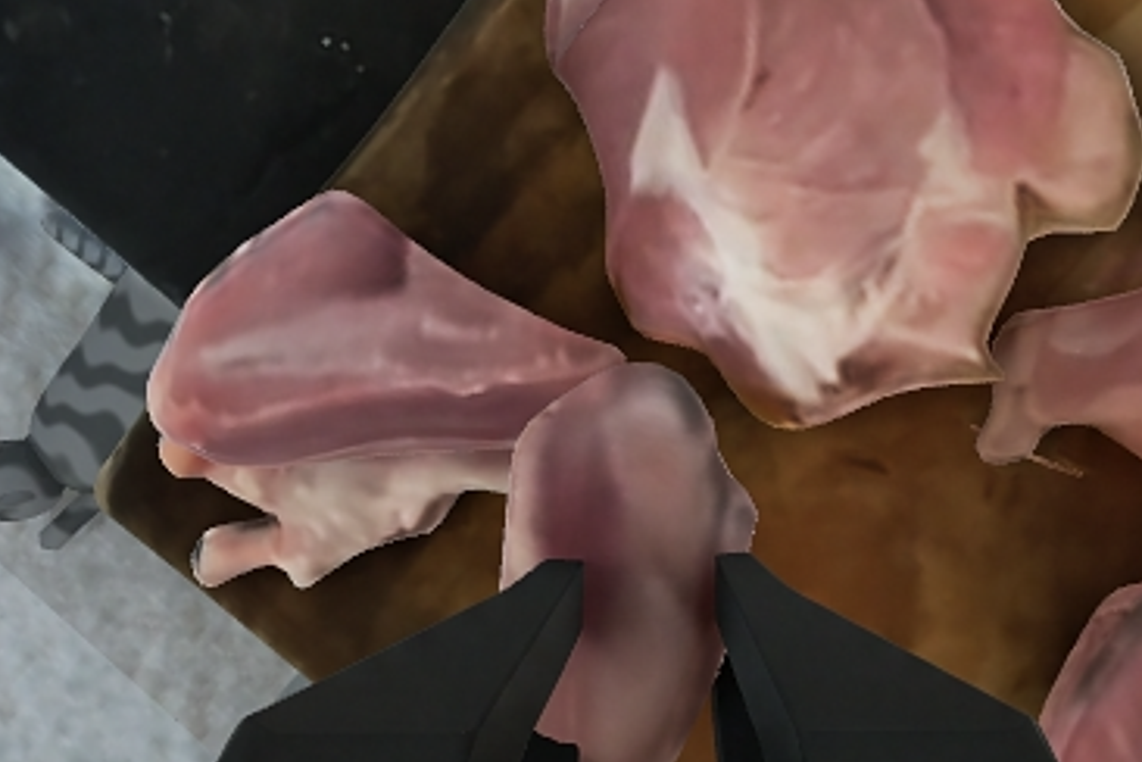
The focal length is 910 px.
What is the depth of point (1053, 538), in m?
0.20
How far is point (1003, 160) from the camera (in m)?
0.18
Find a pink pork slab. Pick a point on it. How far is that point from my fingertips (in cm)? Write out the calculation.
Where the fingertips would meet: pixel (652, 568), depth ≈ 14.4 cm
Pink pork slab: pixel (856, 204), depth ≈ 17.5 cm
Forward = object depth - fingertip depth = 17.5 - 14.4 = 3.1 cm
Right of the fingertips ≈ 3.8 cm
Down from the fingertips ≈ -6.7 cm
Straight-line distance = √(forward² + right² + down²) = √(3.1² + 3.8² + (-6.7)²) = 8.3 cm
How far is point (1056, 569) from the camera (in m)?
0.20
